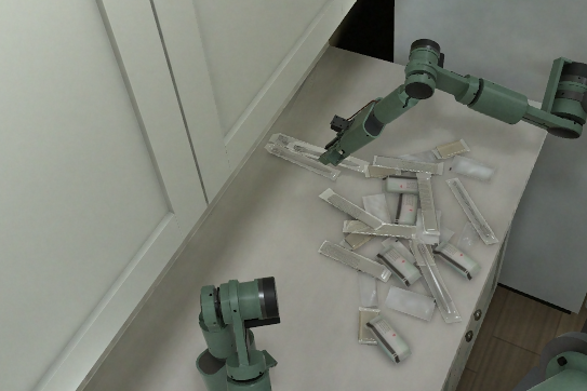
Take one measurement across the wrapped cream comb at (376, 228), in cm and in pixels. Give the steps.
Actual size ≈ 15.1 cm
Edges: (343, 225), (416, 232)
Size in pixels = sqrt((416 - 343)^2 + (232 - 225)^2) = 73 px
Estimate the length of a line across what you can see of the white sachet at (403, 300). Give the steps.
Actual size ≈ 9.2 cm
Edges: (388, 295), (433, 310)
Size in pixels = sqrt((433 - 388)^2 + (310 - 295)^2) = 47 px
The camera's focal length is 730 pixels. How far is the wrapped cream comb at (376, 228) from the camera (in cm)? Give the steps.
Distance = focal length * actual size / size in pixels = 730 * 15.1 / 73 = 151.0 cm
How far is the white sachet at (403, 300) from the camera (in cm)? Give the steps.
Distance = focal length * actual size / size in pixels = 730 * 9.2 / 47 = 142.9 cm
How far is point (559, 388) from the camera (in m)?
0.831
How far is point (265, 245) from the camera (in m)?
1.566
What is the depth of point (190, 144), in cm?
83.9
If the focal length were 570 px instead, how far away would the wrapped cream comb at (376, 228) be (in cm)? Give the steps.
Distance = focal length * actual size / size in pixels = 570 * 15.1 / 73 = 117.9 cm
